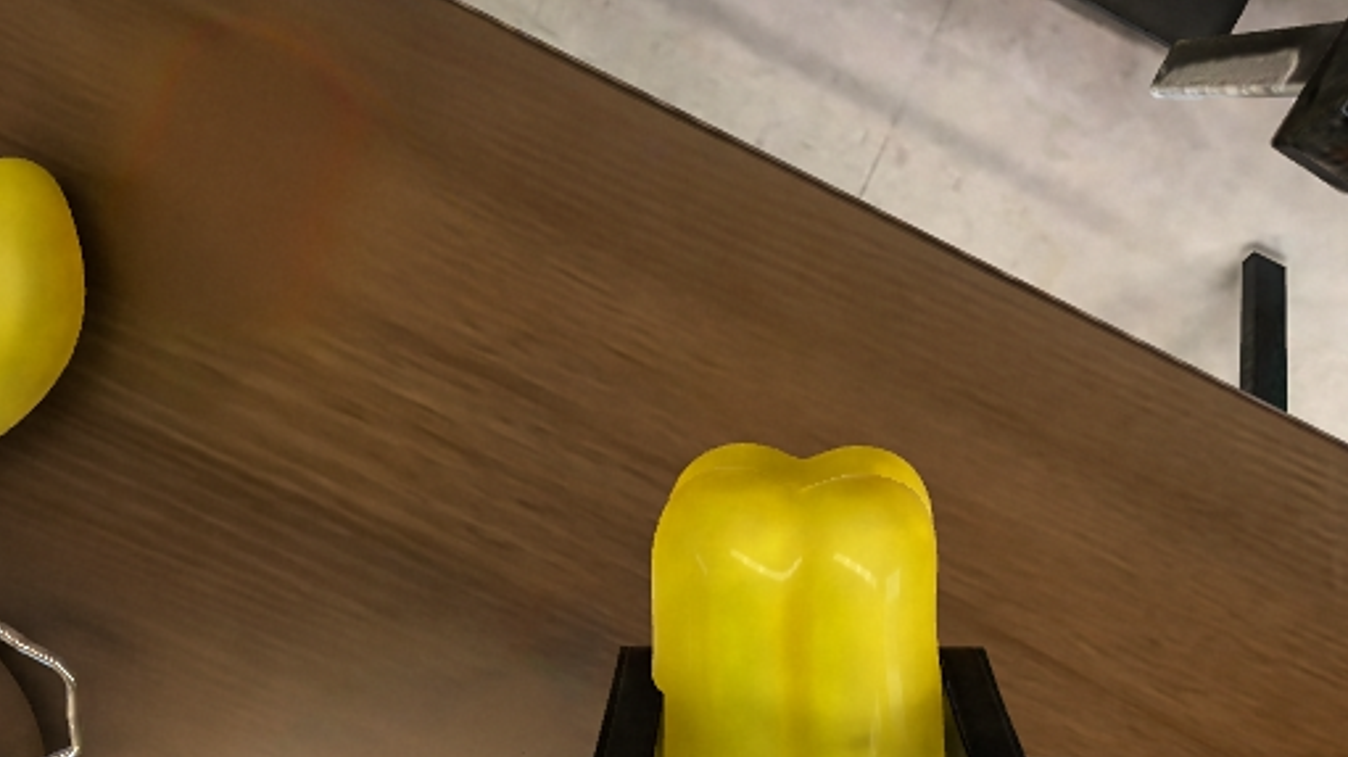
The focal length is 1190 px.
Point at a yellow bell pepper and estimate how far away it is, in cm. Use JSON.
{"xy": [827, 605], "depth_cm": 14.7}
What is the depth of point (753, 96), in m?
0.885
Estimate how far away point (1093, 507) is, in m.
0.261
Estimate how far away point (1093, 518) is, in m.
0.262
